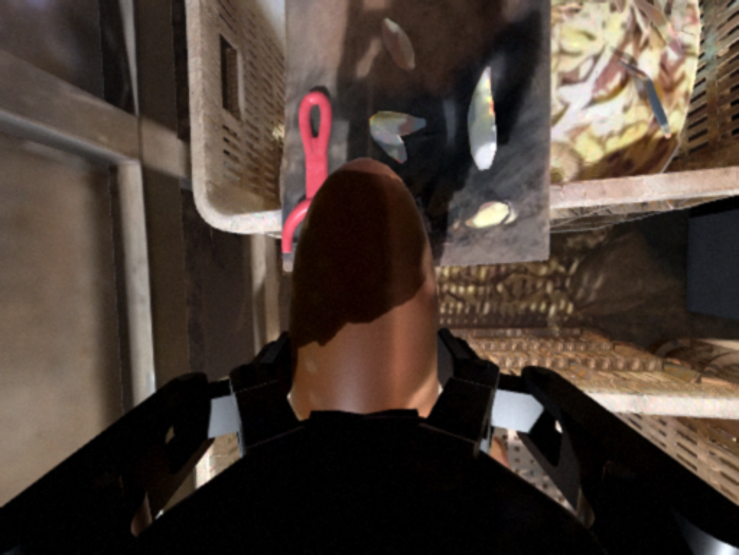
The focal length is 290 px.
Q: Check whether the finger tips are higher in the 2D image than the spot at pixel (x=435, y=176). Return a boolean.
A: false
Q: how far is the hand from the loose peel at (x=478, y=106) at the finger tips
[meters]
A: about 0.20 m
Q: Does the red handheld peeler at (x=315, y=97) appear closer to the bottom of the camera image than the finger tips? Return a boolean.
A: false
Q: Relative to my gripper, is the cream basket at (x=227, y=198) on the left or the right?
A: left
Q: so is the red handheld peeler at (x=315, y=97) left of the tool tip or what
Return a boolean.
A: true
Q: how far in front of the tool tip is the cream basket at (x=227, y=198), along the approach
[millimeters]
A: about 191 mm
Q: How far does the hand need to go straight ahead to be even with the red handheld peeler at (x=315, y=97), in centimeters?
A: about 13 cm
